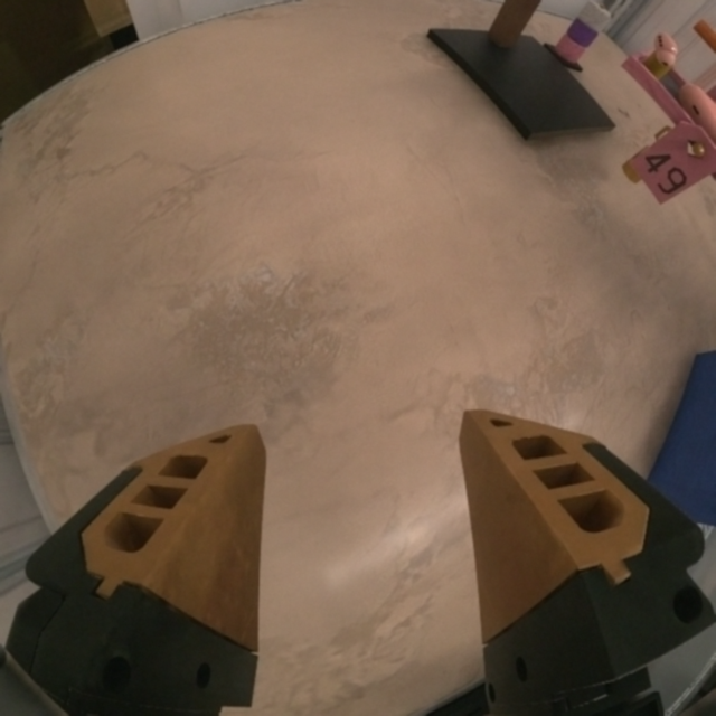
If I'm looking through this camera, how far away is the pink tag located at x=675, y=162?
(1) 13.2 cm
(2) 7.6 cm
1
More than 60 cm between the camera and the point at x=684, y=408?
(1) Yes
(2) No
2
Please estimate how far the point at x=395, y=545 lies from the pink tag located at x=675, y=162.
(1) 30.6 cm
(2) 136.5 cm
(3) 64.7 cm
1
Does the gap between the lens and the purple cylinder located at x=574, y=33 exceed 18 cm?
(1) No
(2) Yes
2
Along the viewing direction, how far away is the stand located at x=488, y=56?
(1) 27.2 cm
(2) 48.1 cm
1
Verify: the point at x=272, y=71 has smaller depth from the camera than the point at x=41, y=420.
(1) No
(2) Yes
1
